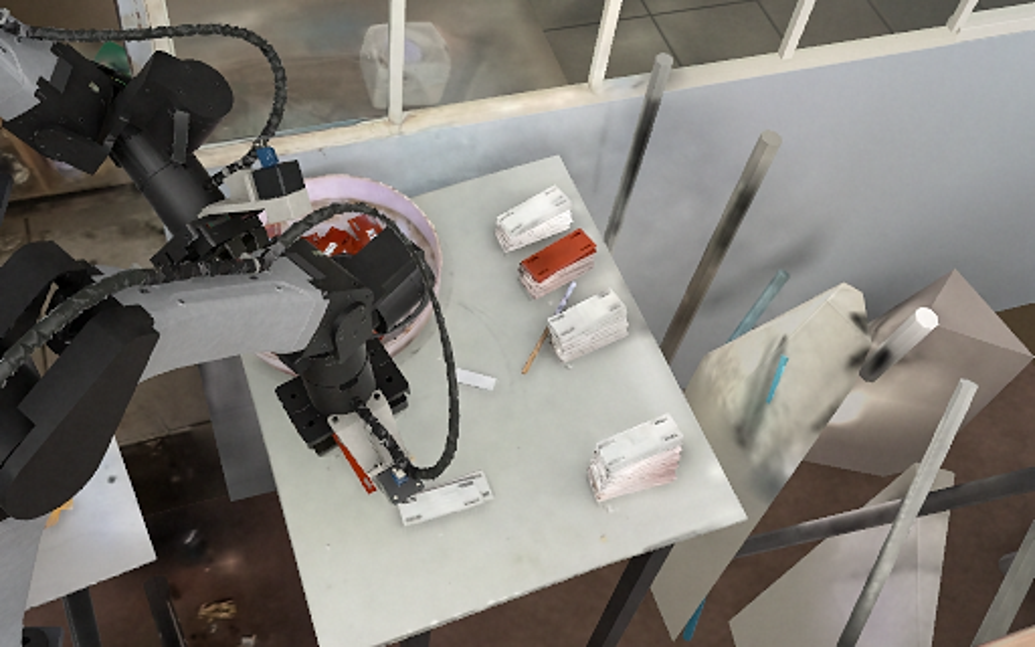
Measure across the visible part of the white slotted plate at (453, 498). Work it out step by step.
Real size ≈ 7.6 cm
Edges: (400, 513), (480, 490)
Size in the image = sqrt((480 - 400)^2 + (513 - 490)^2) = 83 px
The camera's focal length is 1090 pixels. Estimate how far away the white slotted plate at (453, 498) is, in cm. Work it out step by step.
Depth = focal length * real size / size in the image = 1090 * 7.6 / 83 = 99.8 cm
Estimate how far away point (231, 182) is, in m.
0.929
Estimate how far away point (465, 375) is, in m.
1.076
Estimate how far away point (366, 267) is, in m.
0.855
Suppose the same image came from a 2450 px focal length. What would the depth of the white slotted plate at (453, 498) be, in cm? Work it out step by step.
Depth = focal length * real size / size in the image = 2450 * 7.6 / 83 = 224.3 cm
